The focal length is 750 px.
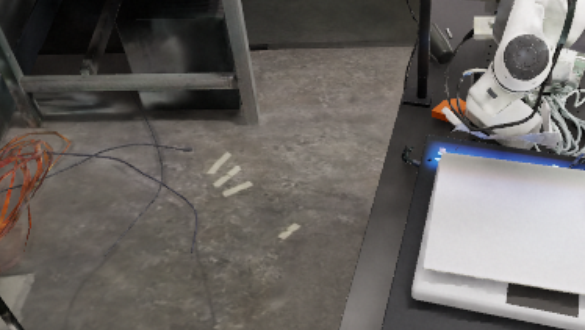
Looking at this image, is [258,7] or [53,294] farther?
[258,7]

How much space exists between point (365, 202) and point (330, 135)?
33.0cm

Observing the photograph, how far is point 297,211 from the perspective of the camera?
251.1cm

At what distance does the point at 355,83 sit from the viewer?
2883 mm

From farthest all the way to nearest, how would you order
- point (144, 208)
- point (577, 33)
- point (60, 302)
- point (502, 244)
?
point (144, 208)
point (60, 302)
point (502, 244)
point (577, 33)

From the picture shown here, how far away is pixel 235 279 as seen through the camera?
2364 millimetres

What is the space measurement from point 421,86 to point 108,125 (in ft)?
5.137

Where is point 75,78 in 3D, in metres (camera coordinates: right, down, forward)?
(-0.767, -0.305, 2.683)

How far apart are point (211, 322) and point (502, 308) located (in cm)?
125.2

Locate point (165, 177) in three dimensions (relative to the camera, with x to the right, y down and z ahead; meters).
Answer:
(-0.446, 0.043, 2.660)

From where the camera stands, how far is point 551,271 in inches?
47.06

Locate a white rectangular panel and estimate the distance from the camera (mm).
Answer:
[515,230], 1251 mm

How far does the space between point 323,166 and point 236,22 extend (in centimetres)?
58.3

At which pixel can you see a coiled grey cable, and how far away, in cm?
(559, 147), 149.1 cm

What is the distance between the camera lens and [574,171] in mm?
1321

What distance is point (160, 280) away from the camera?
2.385 m

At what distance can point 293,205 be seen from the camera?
252.9cm

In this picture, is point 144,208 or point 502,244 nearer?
point 502,244

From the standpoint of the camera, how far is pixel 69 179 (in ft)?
8.840
